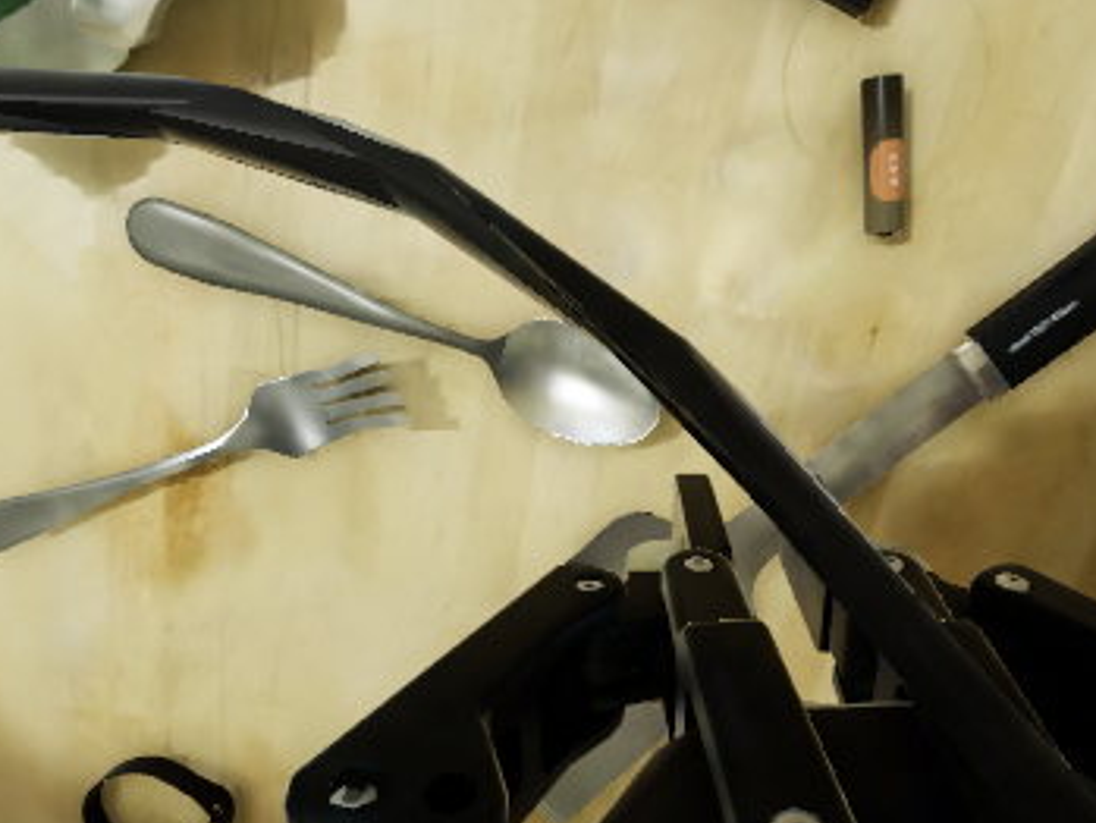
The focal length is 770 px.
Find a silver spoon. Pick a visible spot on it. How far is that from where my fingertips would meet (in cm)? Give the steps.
Where the fingertips would meet: pixel (746, 513), depth ~ 17.3 cm
Silver spoon: pixel (595, 391), depth ~ 28.7 cm
Forward = object depth - fingertip depth = 28.7 - 17.3 = 11.4 cm
Right of the fingertips ~ -3.9 cm
Down from the fingertips ~ -3.9 cm
Distance = sqrt(forward**2 + right**2 + down**2) = sqrt(11.4**2 + (-3.9)**2 + (-3.9)**2) = 12.7 cm
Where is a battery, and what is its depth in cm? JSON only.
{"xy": [877, 193], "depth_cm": 25.8}
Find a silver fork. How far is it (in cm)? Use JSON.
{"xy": [265, 425], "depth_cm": 28.8}
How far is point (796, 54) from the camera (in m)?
0.255
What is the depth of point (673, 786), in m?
0.086
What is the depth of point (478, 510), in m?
0.310
